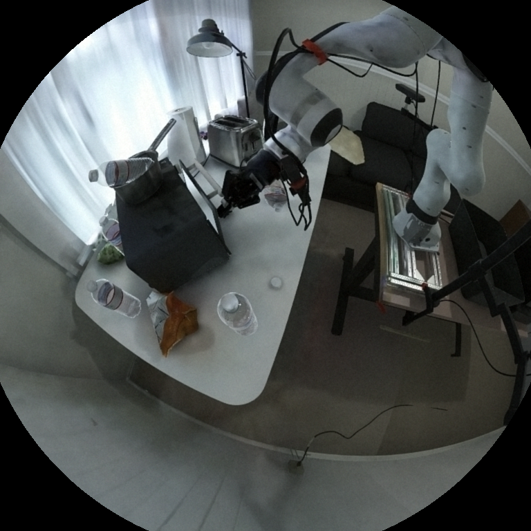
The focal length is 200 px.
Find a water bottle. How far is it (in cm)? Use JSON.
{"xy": [242, 321], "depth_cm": 34.1}
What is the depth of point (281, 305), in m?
0.509
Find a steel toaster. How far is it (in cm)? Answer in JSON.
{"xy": [223, 135], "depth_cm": 65.7}
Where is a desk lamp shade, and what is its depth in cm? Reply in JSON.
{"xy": [207, 50], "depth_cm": 52.1}
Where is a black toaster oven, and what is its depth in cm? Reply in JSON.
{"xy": [161, 239], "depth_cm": 36.7}
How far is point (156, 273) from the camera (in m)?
0.414
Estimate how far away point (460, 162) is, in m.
0.265
